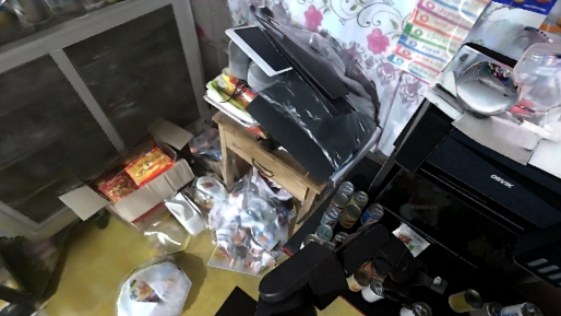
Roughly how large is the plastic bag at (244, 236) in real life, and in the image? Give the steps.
Real size: about 46.3 cm
Opposite edges: (216, 267), (275, 203)
Size in pixels = sqrt((275 - 216)^2 + (267 - 203)^2) = 87 px
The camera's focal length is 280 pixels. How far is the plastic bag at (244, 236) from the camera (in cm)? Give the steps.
Distance = focal length * real size / size in pixels = 280 * 46.3 / 87 = 149.0 cm
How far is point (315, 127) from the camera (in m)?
0.991
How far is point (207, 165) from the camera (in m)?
1.805
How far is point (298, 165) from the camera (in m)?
1.106
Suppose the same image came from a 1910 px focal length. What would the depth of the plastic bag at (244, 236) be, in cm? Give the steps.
Distance = focal length * real size / size in pixels = 1910 * 46.3 / 87 = 1016.5 cm
